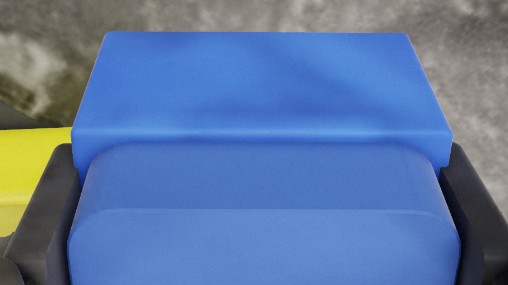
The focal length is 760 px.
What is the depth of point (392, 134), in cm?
12.4
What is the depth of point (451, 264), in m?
0.114
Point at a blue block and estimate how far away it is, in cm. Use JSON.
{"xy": [304, 191], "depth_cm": 11.3}
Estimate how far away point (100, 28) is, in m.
0.225
